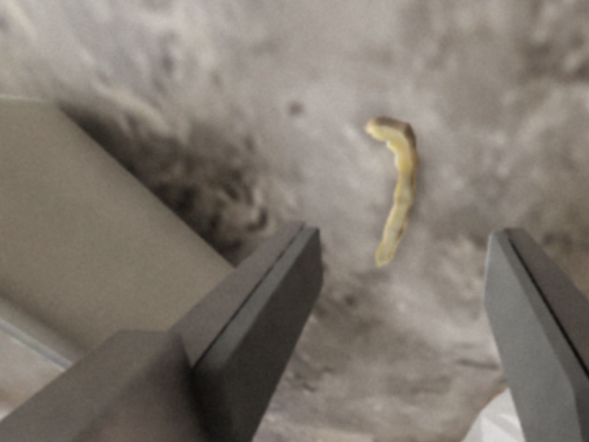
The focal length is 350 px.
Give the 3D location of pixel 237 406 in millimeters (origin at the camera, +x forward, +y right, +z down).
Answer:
(42, -6, 22)

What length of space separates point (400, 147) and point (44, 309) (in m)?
0.098

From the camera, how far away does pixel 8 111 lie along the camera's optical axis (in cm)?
12.5

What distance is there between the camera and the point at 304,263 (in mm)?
65

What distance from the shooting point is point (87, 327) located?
0.094 m

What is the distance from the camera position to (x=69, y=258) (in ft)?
0.342

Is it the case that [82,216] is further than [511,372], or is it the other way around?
[82,216]

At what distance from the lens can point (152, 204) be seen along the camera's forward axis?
0.469 feet

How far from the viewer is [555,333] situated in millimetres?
33

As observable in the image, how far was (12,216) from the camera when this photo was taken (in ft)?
0.335

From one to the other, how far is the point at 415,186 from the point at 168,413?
10.1 cm

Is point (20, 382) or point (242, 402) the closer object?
point (242, 402)

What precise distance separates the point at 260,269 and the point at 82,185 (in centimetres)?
8.7

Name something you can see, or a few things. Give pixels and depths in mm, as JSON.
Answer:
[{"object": "curved yellow-brown scrap", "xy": [390, 129], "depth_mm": 109}]

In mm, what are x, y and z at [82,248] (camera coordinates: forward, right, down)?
(109, -51, 9)

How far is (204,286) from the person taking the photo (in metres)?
0.133

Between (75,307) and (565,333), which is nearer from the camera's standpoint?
(565,333)
